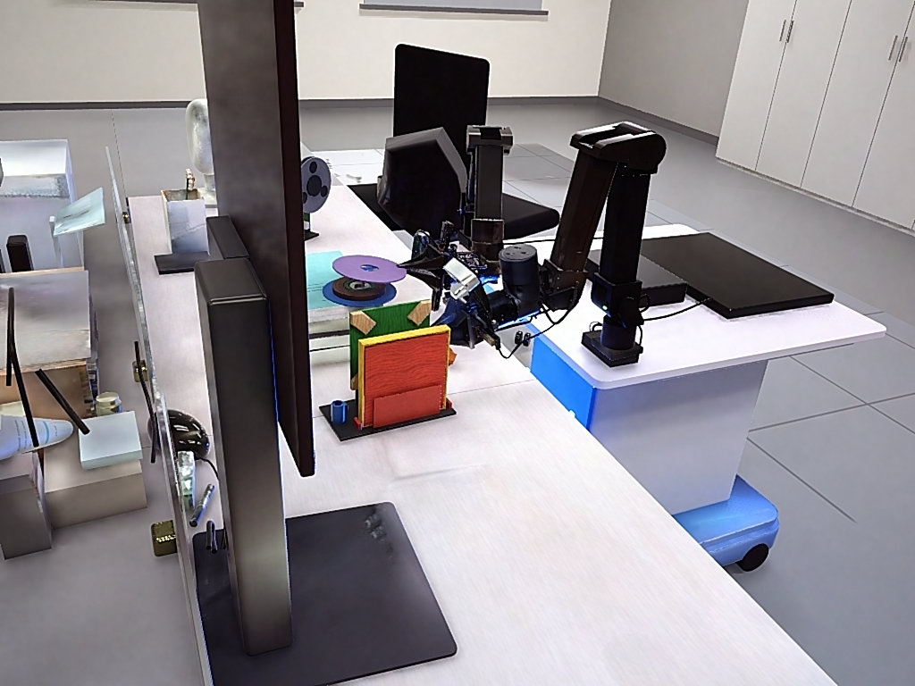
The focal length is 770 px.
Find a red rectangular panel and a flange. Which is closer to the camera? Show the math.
Red rectangular panel: at (399, 374), depth: about 112.2 cm
Flange: at (346, 266), depth: about 132.7 cm
Depths: 112.2 < 132.7
Answer: red rectangular panel
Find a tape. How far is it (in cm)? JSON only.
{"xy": [337, 290], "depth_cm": 131.6}
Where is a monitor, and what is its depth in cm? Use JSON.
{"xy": [281, 604], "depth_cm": 74.6}
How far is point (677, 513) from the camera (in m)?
1.939
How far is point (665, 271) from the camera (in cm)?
167.3
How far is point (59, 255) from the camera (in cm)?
136.2
